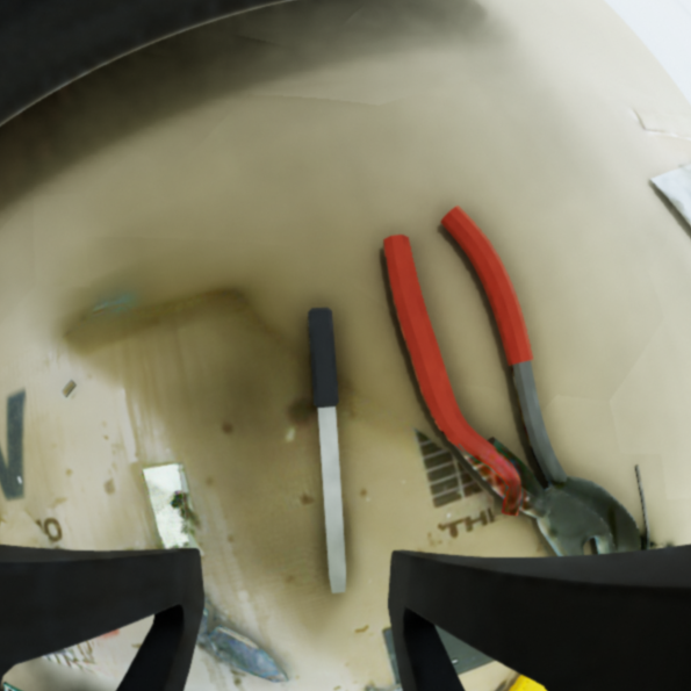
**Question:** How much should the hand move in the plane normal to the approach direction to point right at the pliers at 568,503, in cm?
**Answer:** right 10.9 centimetres, then down 1.1 centimetres

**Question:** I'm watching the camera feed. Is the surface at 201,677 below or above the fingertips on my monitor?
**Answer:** below

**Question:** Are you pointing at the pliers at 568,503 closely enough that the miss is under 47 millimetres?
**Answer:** no

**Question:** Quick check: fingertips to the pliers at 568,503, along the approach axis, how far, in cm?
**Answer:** 6.2 centimetres

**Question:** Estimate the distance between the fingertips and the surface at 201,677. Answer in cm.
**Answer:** 12.2 centimetres

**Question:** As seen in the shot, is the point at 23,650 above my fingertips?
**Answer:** no

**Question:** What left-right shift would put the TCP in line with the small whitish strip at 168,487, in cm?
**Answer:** left 5.3 centimetres

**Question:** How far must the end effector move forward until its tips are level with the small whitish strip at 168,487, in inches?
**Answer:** 2.8 inches

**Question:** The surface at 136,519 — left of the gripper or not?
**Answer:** yes

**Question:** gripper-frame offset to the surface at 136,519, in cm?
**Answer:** left 6.9 centimetres, then down 1.7 centimetres, then forward 7.2 centimetres

